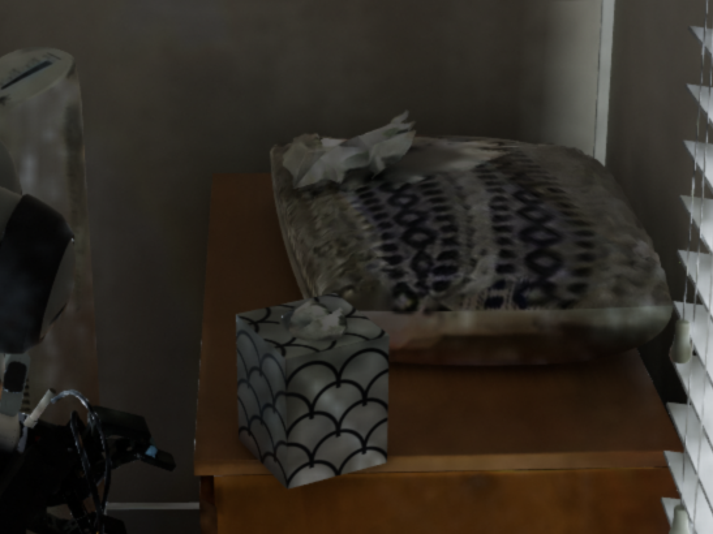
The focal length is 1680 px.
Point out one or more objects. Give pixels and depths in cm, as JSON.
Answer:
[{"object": "patterned tissue box", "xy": [344, 430], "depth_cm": 157.1}]

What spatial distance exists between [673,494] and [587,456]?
0.097 m

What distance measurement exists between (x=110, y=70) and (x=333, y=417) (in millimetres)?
1003

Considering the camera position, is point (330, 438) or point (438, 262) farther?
point (438, 262)

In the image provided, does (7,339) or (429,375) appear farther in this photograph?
(429,375)

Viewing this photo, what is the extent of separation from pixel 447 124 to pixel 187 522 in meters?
0.797

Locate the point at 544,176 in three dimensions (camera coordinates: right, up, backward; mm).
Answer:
(218, 105, -1960)

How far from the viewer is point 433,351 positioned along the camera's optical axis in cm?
177.7

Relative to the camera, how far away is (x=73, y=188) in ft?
6.858

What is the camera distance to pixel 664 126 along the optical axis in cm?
199.6

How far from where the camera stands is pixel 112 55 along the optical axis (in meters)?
2.395

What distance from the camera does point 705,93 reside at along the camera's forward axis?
1214 millimetres

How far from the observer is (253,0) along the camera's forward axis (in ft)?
7.739

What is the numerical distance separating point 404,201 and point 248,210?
0.387 meters

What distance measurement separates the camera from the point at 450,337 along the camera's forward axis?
1.767 meters

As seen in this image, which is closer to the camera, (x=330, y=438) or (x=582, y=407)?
(x=330, y=438)

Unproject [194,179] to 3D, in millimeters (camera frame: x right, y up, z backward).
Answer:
(-239, 130, -2477)

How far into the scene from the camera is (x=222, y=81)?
2.411 meters
